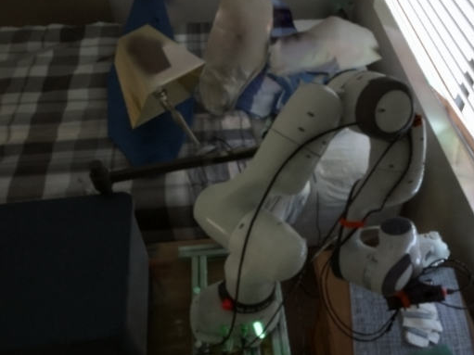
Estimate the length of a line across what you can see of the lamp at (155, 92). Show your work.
Physical span ≈ 27.2 cm
Opposite edges: (124, 97), (195, 86)
Span in the image = √((195 − 124)² + (97 − 86)²) = 72 px
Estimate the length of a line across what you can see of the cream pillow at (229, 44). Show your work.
Physical span ≈ 23.7 cm
Opposite edges: (207, 39), (267, 55)
Span in the image = √((267 − 207)² + (55 − 39)²) = 62 px
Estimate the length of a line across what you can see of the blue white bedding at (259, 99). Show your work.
Physical span ≈ 17.2 cm
Opposite edges: (250, 116), (272, 78)
Span in the image = √((272 − 250)² + (116 − 78)²) = 44 px
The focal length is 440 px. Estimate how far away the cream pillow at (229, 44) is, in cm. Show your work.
Depth = focal length × physical span / span in the image = 440 × 23.7 / 62 = 168.2 cm
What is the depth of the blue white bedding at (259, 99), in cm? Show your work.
Depth = focal length × physical span / span in the image = 440 × 17.2 / 44 = 172.0 cm
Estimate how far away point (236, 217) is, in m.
0.822
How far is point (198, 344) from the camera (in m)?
1.067
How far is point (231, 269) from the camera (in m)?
0.932
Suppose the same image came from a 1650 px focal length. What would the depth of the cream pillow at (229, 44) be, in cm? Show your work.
Depth = focal length × physical span / span in the image = 1650 × 23.7 / 62 = 630.7 cm
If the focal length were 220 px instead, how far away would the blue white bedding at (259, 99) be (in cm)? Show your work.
Depth = focal length × physical span / span in the image = 220 × 17.2 / 44 = 86.0 cm
